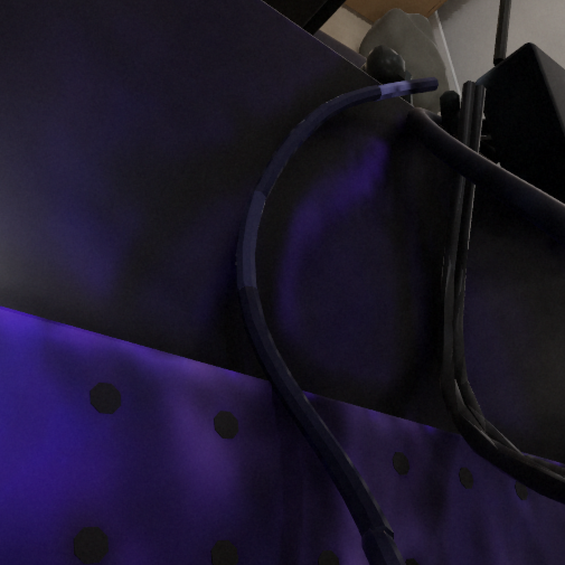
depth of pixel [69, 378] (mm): 115
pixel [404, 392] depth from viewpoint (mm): 189
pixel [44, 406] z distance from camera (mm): 110
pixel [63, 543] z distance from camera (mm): 102
